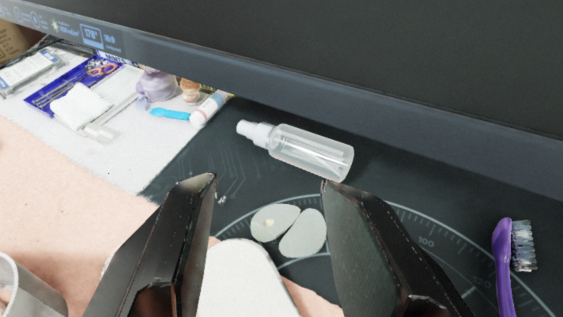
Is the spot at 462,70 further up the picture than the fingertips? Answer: Yes.
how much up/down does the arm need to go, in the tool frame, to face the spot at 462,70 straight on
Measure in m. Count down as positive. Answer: -0.034
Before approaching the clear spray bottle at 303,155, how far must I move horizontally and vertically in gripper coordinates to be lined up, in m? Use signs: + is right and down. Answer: (+0.037, +0.068)
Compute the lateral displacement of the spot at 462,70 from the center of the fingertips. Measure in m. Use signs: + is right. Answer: +0.064
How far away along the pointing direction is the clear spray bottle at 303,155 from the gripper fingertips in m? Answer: 0.142
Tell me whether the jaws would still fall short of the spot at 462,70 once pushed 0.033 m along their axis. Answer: No.
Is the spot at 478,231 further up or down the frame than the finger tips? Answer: Down.
